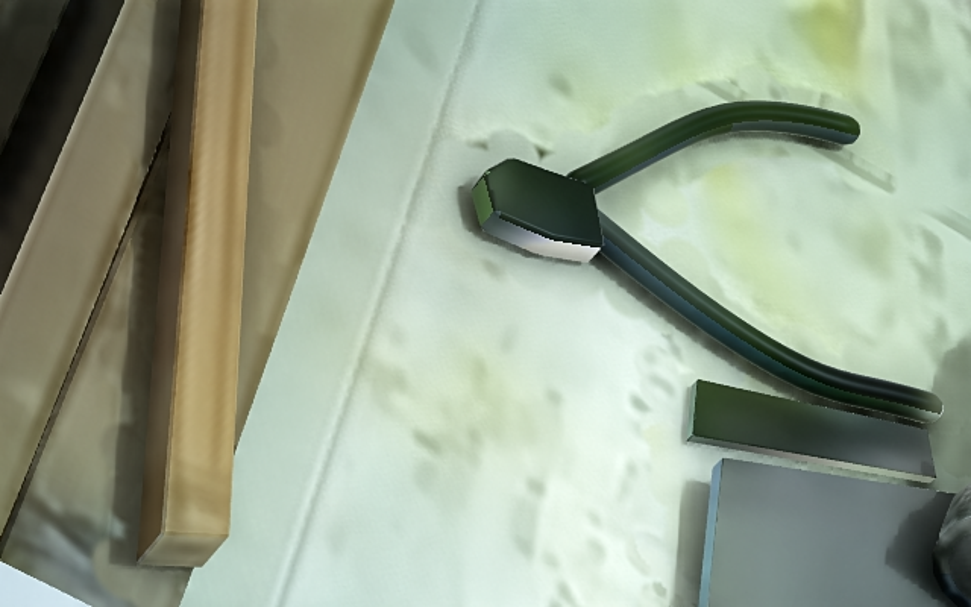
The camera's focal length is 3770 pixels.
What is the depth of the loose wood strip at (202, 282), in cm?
72.7
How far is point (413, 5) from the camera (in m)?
0.875
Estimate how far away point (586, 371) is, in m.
0.838
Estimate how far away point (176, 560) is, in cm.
64.1
